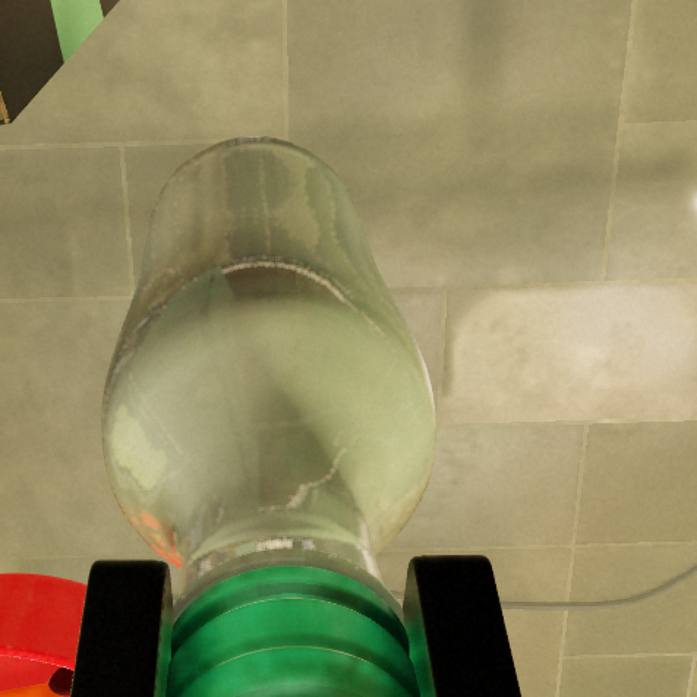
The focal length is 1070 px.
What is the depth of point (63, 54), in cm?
15.4
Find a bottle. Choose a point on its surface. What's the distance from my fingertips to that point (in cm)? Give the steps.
Where the fingertips would meet: at (287, 630), depth ≈ 10.8 cm
Bottle: at (224, 375), depth ≈ 13.4 cm
Ahead = object depth - fingertip depth = 13.4 - 10.8 = 2.6 cm
Right of the fingertips ≈ -0.7 cm
Down from the fingertips ≈ -2.5 cm
Straight-line distance = √(ahead² + right² + down²) = √(2.6² + (-0.7)² + (-2.5)²) = 3.7 cm
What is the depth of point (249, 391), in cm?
13.2
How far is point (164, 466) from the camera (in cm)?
13.5
